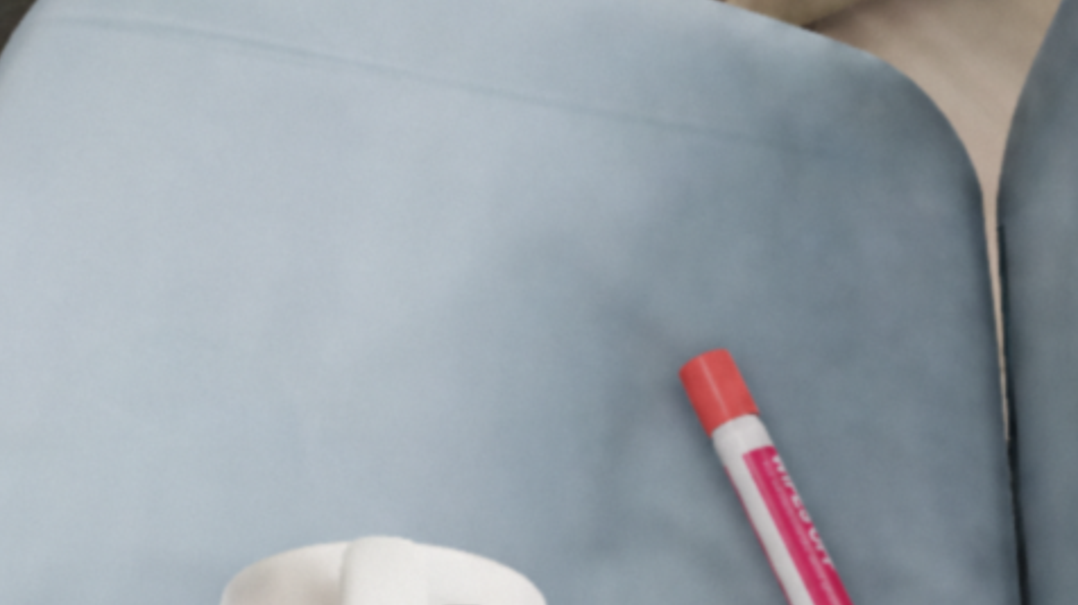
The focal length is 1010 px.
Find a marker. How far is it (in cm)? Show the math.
Pixel: (789, 538)
Endpoints: (772, 568), (821, 544)
Size in pixels = sqrt((821 - 772)^2 + (568 - 544)^2) = 55 px
Actual size ≈ 1.6 cm
Distance from the camera = focal length * actual size / size in pixels = 1010 * 1.6 / 55 = 29.4 cm
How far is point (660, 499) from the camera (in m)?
0.332
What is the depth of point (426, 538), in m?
0.327
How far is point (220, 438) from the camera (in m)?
0.339
